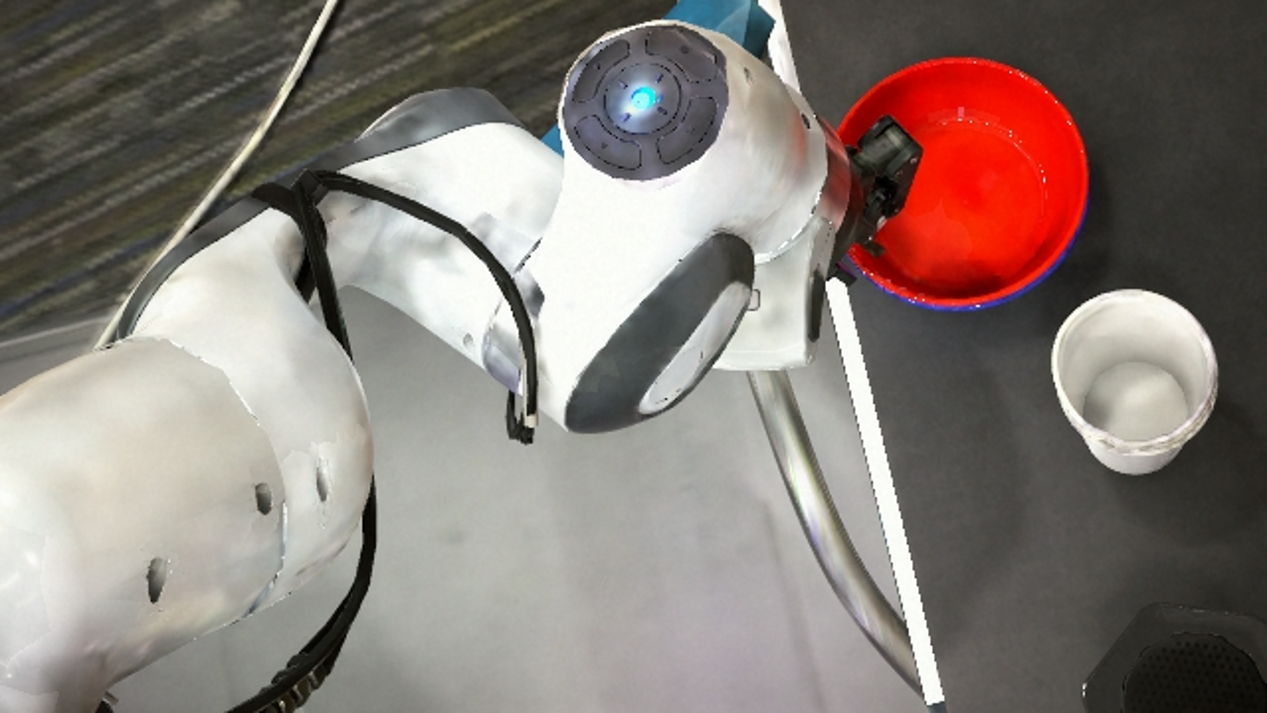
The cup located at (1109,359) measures 0.3 ft across.
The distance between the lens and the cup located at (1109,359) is 4.6 ft.
